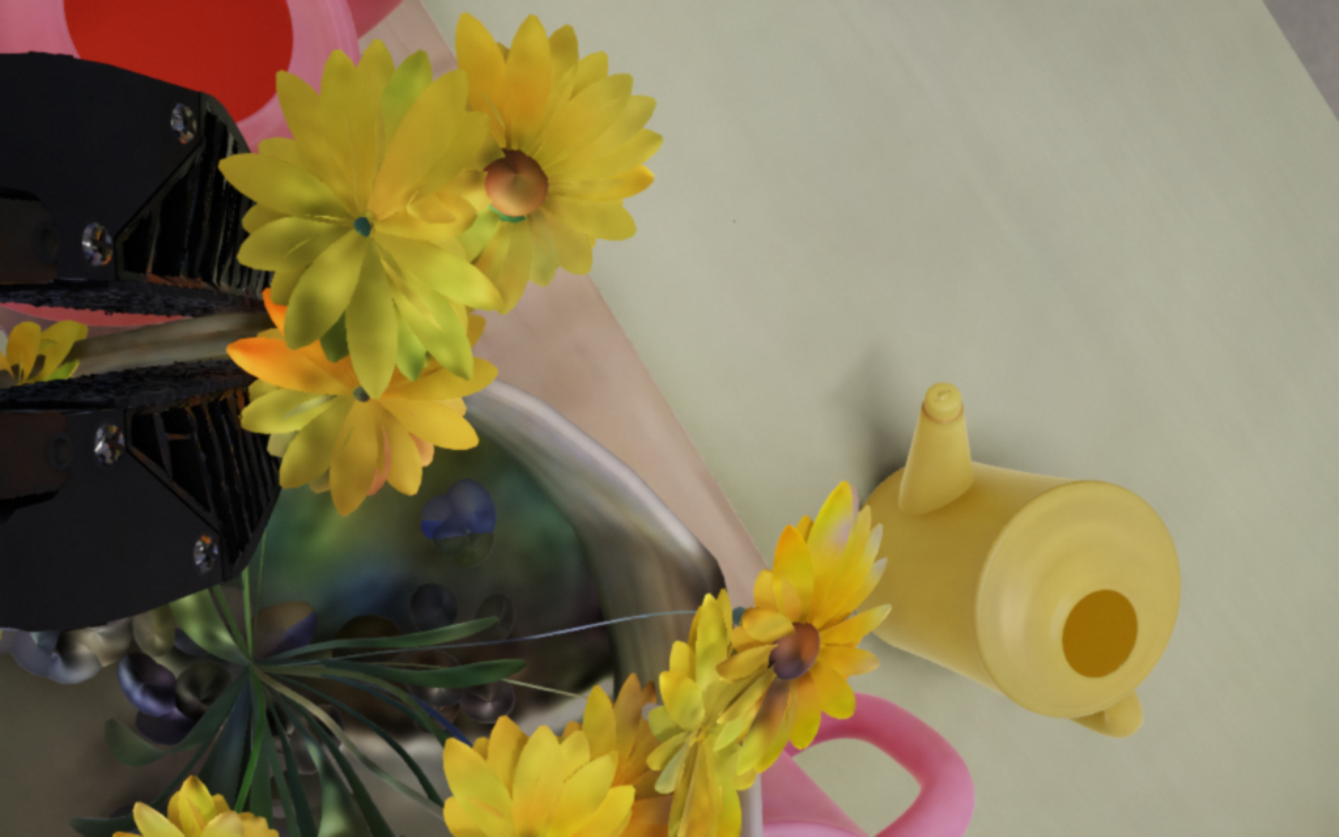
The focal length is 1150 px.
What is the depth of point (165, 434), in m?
0.137
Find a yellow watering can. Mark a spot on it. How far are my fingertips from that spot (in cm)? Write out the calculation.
Where the fingertips would meet: pixel (284, 337), depth ≈ 19.7 cm
Yellow watering can: pixel (1092, 568), depth ≈ 45.8 cm
Forward = object depth - fingertip depth = 45.8 - 19.7 = 26.1 cm
Right of the fingertips ≈ 23.5 cm
Down from the fingertips ≈ 7.4 cm
Total distance = √(forward² + right² + down²) = √(26.1² + 23.5² + 7.4²) = 35.9 cm
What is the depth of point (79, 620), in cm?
12.1
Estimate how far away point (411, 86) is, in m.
0.146
